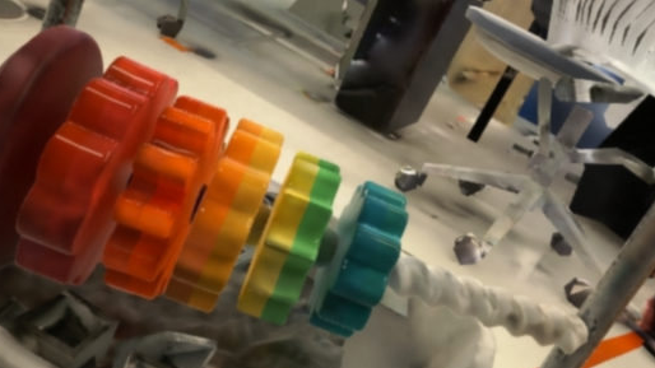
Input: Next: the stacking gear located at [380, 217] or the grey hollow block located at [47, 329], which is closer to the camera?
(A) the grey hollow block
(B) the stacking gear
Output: (A)
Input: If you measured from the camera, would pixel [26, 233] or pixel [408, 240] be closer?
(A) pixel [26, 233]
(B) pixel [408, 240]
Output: (A)
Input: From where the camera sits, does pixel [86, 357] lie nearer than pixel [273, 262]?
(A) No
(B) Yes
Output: (B)
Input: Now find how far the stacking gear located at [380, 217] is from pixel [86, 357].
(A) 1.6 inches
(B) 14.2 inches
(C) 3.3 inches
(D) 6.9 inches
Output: (D)
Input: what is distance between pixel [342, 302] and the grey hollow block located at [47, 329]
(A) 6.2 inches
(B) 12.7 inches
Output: (A)
